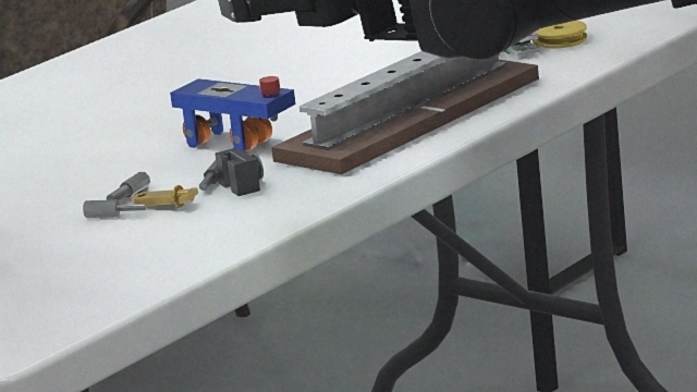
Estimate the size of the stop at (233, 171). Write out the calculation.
True size ≈ 4.3 cm
Endpoints: (217, 174), (263, 168)
Size in the image = √((263 - 217)² + (174 - 168)²) = 46 px
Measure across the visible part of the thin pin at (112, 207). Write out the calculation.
True size ≈ 5.7 cm
Endpoints: (82, 209), (146, 206)
Size in the image = √((146 - 82)² + (209 - 206)²) = 64 px
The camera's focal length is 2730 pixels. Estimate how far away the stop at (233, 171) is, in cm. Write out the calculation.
Depth = focal length · true size / size in the image = 2730 · 4.3 / 46 = 255.2 cm
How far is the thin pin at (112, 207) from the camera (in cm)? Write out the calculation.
Depth = focal length · true size / size in the image = 2730 · 5.7 / 64 = 243.1 cm
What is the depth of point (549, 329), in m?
3.810
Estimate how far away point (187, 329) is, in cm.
224.2
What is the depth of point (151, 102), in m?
2.726
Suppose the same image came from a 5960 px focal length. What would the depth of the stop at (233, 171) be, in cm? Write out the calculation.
Depth = focal length · true size / size in the image = 5960 · 4.3 / 46 = 557.1 cm
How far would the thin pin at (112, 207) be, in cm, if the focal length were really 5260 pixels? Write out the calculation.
Depth = focal length · true size / size in the image = 5260 · 5.7 / 64 = 468.5 cm
